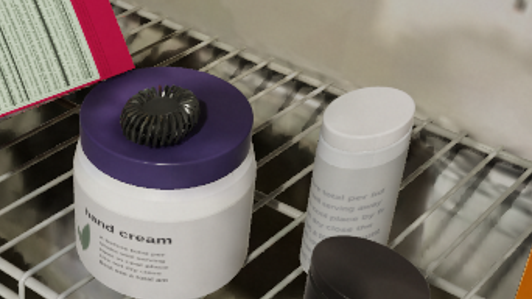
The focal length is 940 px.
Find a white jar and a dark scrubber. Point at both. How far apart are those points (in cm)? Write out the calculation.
White jar: at (179, 237), depth ≈ 44.0 cm
Dark scrubber: at (151, 105), depth ≈ 42.9 cm
Offset in the image plane ≈ 6.2 cm
Depth offset = 44.0 - 42.9 = 1.1 cm
Total distance = √(offset in the image plane² + depth offset²) = √(6.2² + 1.1²) = 6.3 cm
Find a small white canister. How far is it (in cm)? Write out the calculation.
Position in the image: (341, 207)
Edges: (309, 189), (396, 203)
Size in pixels = √((396 - 309)² + (203 - 189)²) = 88 px
True size ≈ 4.2 cm
Depth = focal length · true size / size in pixels = 940 · 4.2 / 88 = 44.9 cm
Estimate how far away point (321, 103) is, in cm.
70.8
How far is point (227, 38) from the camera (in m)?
0.738
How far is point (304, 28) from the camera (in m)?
0.687
